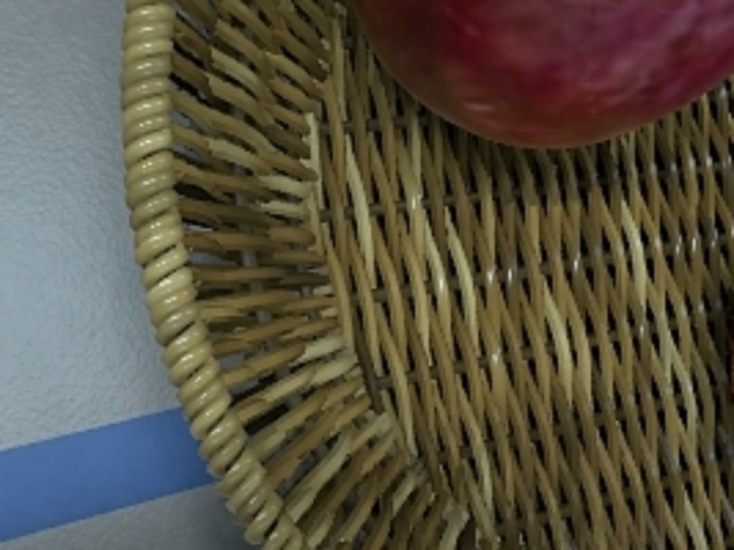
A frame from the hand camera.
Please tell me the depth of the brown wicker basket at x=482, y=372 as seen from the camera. 21.6 centimeters.
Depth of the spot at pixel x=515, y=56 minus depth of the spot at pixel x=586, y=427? -5.6 centimeters.
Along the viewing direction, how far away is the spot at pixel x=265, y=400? 17.1 centimeters.
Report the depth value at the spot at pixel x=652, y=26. 15.3 centimeters.
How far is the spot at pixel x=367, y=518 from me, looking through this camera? 18.0 centimeters.
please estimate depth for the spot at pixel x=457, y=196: 21.6 centimeters.
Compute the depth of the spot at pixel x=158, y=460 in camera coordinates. 20.0 centimeters.
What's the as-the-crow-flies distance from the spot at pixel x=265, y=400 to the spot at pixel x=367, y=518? 2.8 centimeters.
